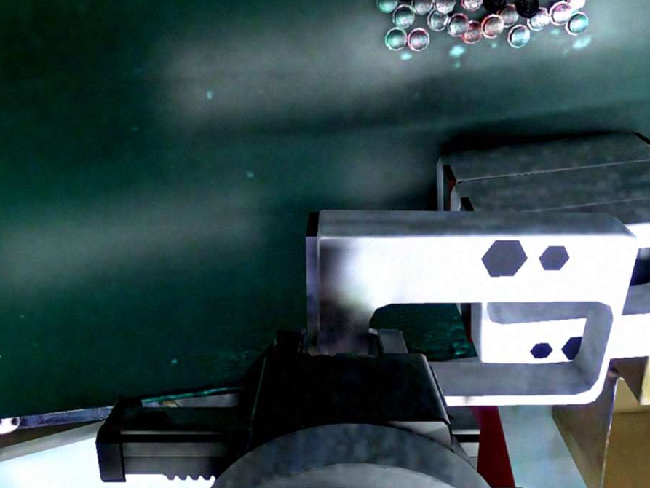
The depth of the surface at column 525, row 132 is 30.1 centimetres.
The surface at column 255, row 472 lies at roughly 9.7 centimetres from the camera.
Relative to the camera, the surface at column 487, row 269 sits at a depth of 18.3 centimetres.
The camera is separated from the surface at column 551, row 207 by 24.1 centimetres.
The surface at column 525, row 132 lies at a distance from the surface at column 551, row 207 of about 7.3 centimetres.
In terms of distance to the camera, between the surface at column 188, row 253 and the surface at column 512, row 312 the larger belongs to the surface at column 188, row 253.
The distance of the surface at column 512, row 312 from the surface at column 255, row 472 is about 18.2 centimetres.
